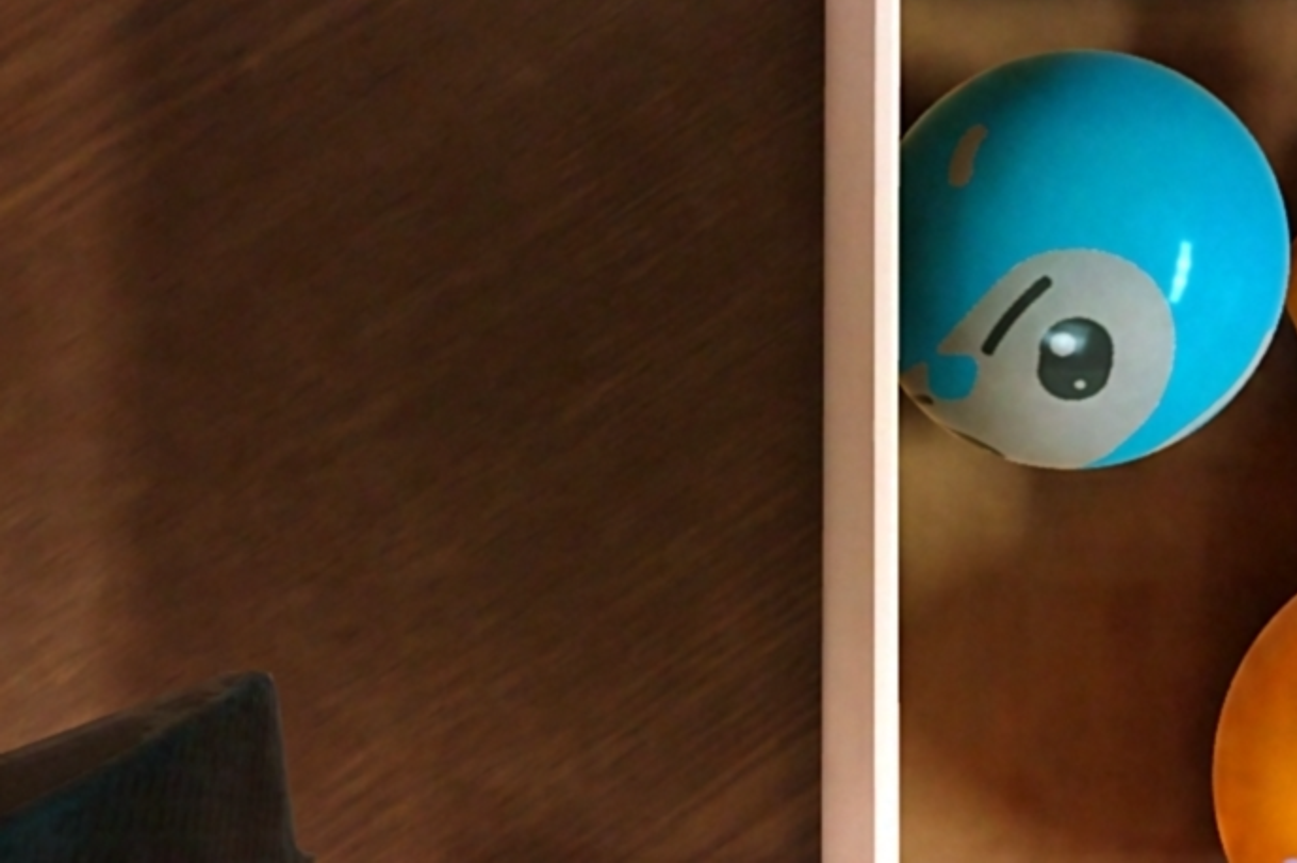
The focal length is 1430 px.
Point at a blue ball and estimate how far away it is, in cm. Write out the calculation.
Position in the image: (1067, 287)
Endpoints: (1093, 48), (1093, 466)
Apparent size = 466 - 48 = 418 px
True size: about 5.6 cm
Depth = focal length * true size / apparent size = 1430 * 5.6 / 418 = 19.2 cm
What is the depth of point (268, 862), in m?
0.079
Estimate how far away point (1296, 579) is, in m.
0.235
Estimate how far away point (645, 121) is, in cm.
23.5
